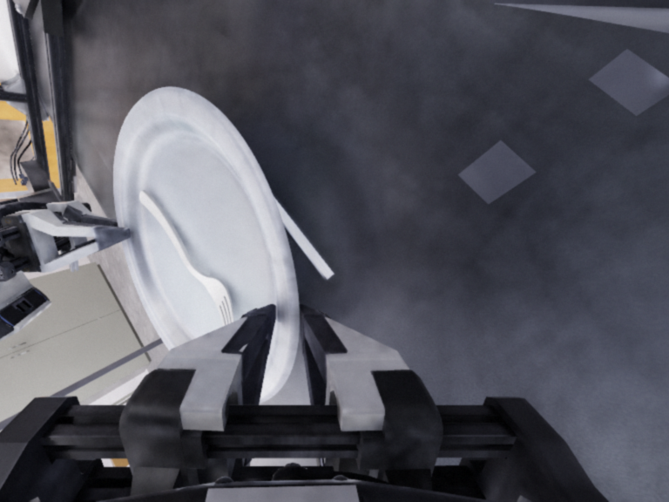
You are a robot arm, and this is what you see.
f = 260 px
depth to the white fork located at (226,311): 0.201 m.
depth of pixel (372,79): 0.140 m.
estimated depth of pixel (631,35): 0.103 m.
